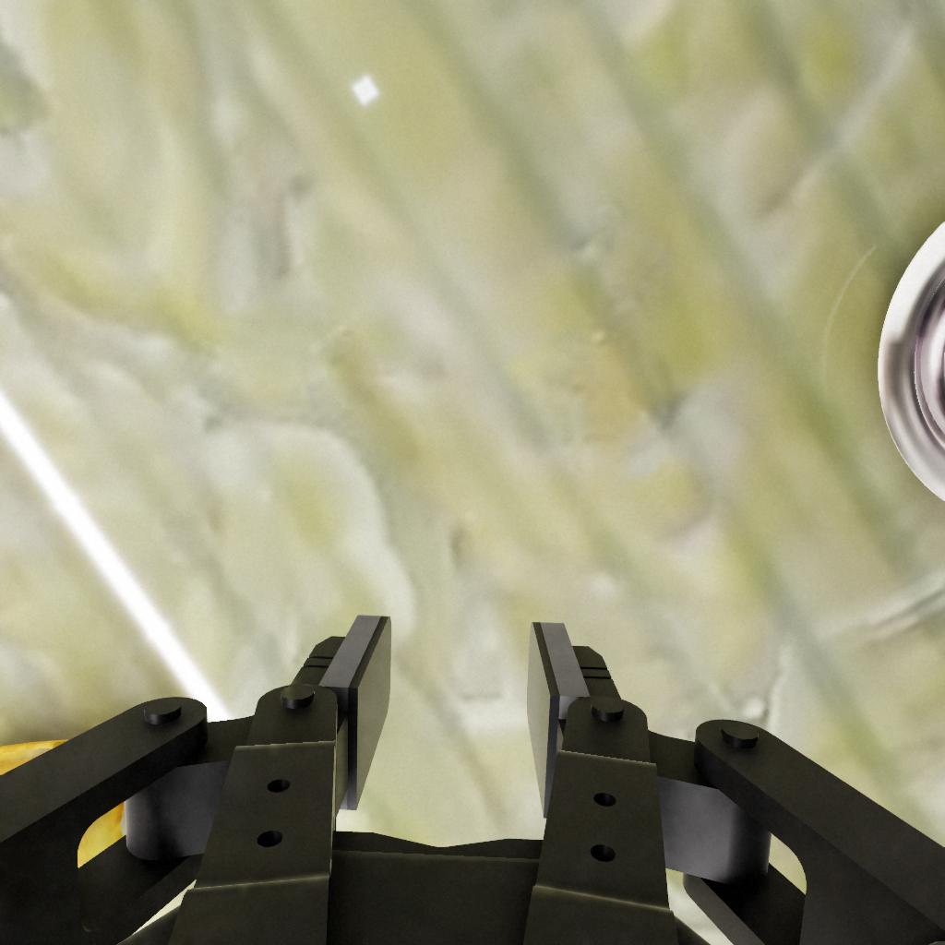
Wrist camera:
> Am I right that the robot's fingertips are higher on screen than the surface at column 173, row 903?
Yes.
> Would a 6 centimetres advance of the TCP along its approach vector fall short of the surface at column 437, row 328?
Yes.
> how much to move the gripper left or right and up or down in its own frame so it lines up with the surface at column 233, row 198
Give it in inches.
Shift 2.9 inches left and 4.6 inches up.
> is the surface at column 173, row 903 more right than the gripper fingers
No.
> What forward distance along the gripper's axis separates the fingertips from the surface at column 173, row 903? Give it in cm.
Estimated 10.0 centimetres.
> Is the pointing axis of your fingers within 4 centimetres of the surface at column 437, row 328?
No.
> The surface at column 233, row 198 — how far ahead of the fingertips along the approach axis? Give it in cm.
About 9.6 centimetres.
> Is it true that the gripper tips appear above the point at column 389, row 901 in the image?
Yes.
